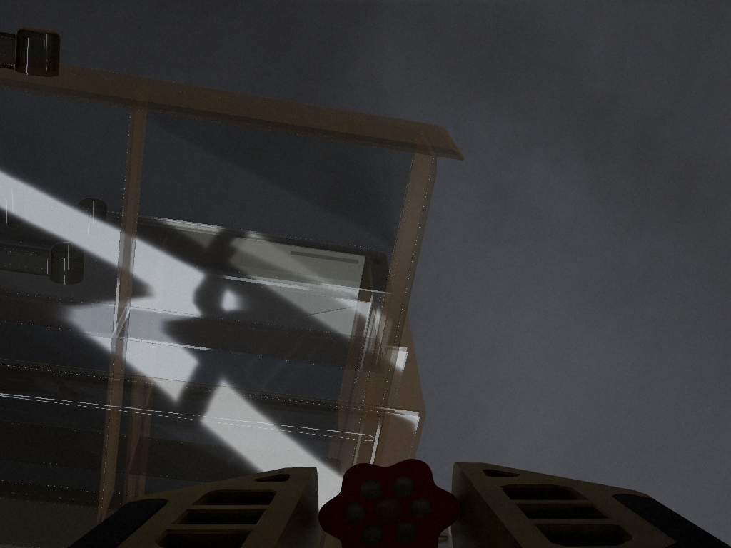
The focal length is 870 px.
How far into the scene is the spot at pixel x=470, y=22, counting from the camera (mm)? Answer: Roughly 282 millimetres.
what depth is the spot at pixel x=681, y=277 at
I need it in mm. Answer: Roughly 325 millimetres.
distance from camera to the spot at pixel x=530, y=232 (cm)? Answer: Roughly 31.4 centimetres.
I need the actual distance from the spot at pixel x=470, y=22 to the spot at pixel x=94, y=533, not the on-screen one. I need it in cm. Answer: Roughly 21.6 centimetres.
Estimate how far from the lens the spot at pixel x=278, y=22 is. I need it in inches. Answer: Roughly 11.0 inches.
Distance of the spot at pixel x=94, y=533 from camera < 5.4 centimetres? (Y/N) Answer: N.
